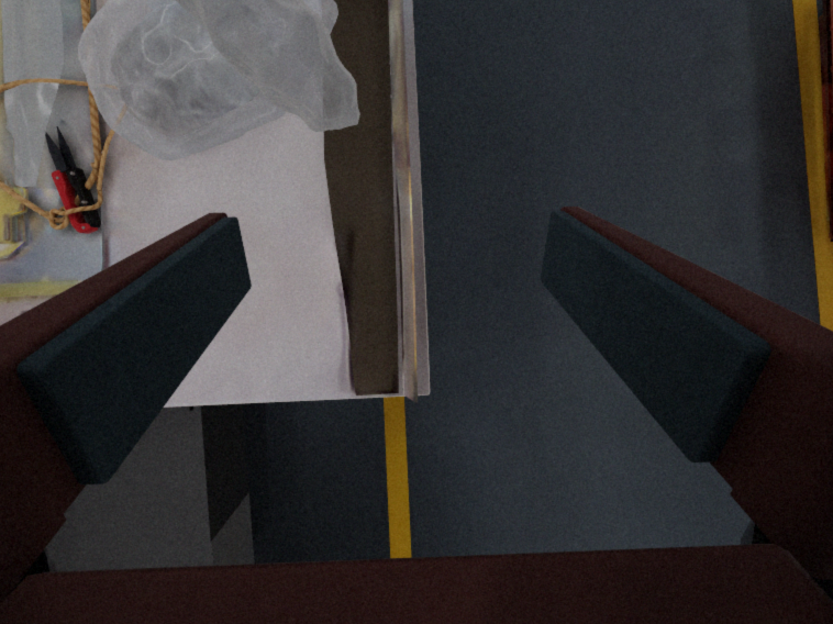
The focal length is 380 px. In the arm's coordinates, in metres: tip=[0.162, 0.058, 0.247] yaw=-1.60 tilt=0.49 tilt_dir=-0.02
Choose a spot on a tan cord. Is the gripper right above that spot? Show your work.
Tan cord: at (98, 154)
Spot straight below the gripper: (395, 279)
Gap right in the picture ≈ -0.266 m
Gap up in the picture ≈ 0.118 m
Picture right, in the arm's axes = (cos(yaw), sin(yaw)) = (cos(-1.60), sin(-1.60)) = (-0.029, -1.000)
Picture up, in the arm's axes = (-sin(yaw), cos(yaw)) = (1.000, -0.029)
Move = gap right × picture right + gap up × picture up = -0.266 × (-0.029, -1.000) + 0.118 × (1.000, -0.029) = (0.126, 0.263) m
New position = tip + move = (0.162, 0.058) + (0.126, 0.263) = (0.288, 0.321) m
Length of the move = √(0.126² + 0.263²) = 0.292 m
Lined up (within 0.02 m)? 0.292 ≥ 0.02, so no
